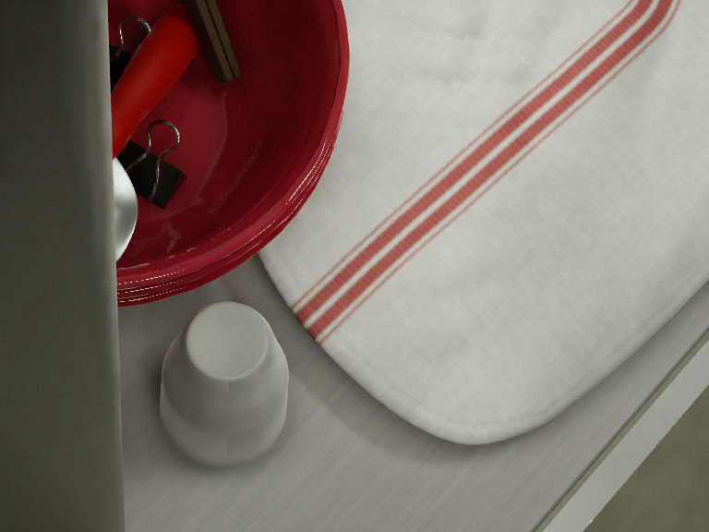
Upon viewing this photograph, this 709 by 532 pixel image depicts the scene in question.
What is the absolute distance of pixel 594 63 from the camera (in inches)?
30.77

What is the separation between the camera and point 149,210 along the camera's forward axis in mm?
757

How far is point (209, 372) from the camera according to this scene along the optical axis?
68.6 cm

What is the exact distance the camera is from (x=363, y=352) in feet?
2.439

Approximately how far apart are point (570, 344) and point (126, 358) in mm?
147

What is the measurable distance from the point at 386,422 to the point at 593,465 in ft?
0.236

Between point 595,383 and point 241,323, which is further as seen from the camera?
point 595,383

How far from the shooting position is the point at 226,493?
742mm

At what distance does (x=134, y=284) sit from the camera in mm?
689

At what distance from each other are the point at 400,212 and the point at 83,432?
0.407 m

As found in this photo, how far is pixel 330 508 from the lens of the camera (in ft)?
2.438

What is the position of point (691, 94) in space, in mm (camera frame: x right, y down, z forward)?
(116, -59, 782)

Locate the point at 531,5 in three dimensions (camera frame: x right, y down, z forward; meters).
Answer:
(0.061, -0.090, 0.790)

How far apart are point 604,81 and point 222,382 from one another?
0.605 feet

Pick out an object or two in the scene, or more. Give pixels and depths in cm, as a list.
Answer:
- wooden peg (222,56): 76.1 cm
- small white shaker (232,378): 68.6 cm
- binder clip (153,177): 75.6 cm

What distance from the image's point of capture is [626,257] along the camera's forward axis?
76.1 centimetres

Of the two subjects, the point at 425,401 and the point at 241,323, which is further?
the point at 425,401
